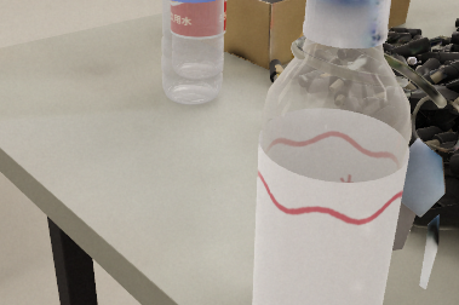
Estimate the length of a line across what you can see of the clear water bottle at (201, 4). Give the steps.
True size ≈ 6.2 cm
Endpoints: (162, 4), (224, 4)
Size in the image = 224 - 162 = 62 px
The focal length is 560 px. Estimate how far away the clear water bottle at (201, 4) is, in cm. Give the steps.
Distance = focal length * true size / size in the image = 560 * 6.2 / 62 = 56.0 cm
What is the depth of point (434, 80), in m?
0.536
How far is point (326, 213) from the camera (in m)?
0.221
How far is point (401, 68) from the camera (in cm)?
23.6
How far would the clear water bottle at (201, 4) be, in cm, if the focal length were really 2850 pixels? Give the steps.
Distance = focal length * true size / size in the image = 2850 * 6.2 / 62 = 285.0 cm
